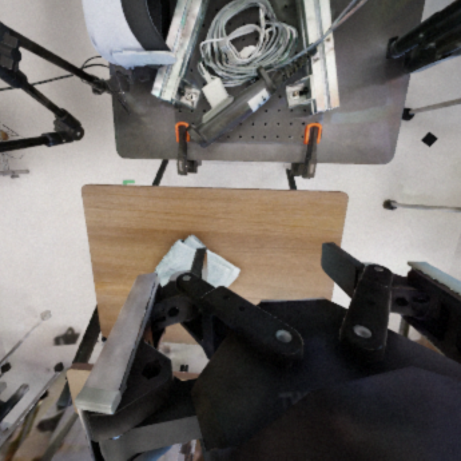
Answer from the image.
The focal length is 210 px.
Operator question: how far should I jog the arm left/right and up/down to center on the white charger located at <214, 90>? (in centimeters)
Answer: Left by 4 cm / up by 20 cm.
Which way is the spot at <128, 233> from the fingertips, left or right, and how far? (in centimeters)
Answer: Left by 26 cm.
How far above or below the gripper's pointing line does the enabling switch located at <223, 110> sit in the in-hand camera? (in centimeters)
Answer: Up by 16 cm.
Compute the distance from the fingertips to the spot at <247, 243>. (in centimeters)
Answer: Roughly 34 cm.
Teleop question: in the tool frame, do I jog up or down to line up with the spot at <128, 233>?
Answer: Down.
